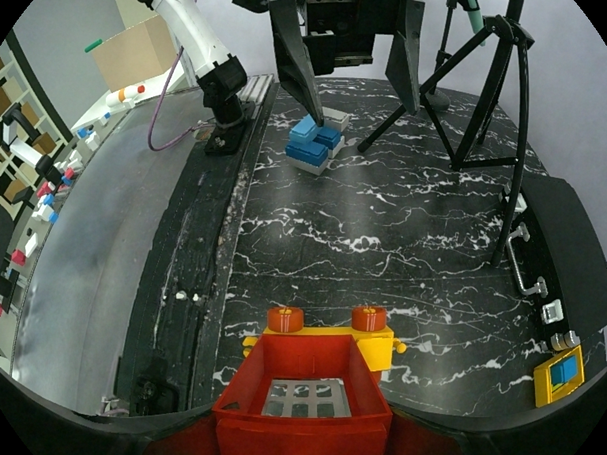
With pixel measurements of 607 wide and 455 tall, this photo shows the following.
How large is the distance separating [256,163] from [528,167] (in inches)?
24.32

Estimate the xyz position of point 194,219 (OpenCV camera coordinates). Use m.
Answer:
(-0.177, -0.014, 0.370)

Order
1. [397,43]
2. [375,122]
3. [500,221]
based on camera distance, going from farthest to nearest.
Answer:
[375,122] > [500,221] > [397,43]

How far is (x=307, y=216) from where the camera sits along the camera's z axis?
0.356 meters

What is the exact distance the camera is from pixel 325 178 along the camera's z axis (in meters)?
0.393

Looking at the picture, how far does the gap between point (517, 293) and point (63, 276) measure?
32.49 inches

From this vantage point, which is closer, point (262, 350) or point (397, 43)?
point (262, 350)

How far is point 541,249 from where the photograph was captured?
237 millimetres

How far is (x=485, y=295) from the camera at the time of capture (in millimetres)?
265

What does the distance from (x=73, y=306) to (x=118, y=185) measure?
0.945ft

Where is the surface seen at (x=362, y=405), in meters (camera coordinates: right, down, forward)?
(0.030, 0.092, 0.100)

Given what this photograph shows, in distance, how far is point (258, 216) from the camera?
363 mm

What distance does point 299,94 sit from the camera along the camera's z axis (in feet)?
0.698

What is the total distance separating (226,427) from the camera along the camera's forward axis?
0.195ft

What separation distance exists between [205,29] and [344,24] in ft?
0.951

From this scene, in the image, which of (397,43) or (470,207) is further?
(470,207)

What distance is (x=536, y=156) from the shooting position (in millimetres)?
411
